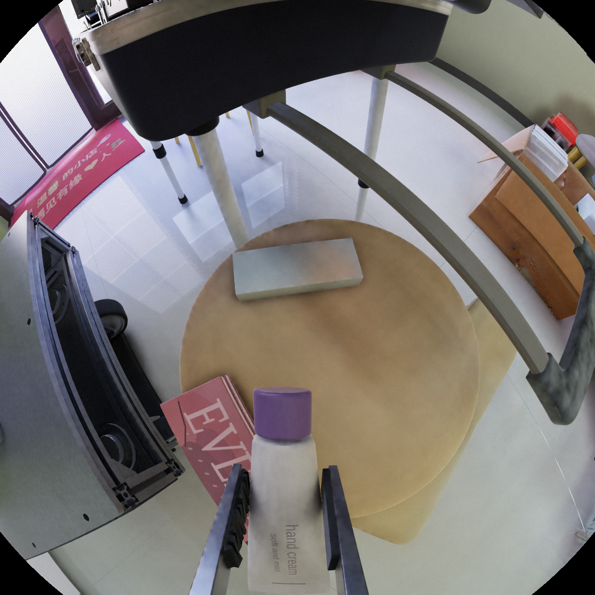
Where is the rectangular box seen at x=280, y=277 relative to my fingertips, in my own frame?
Left: 0.9 cm, up: 8.0 cm, forward: 14.1 cm
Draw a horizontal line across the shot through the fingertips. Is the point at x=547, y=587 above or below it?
Below
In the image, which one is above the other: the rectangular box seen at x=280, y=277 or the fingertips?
The rectangular box seen at x=280, y=277
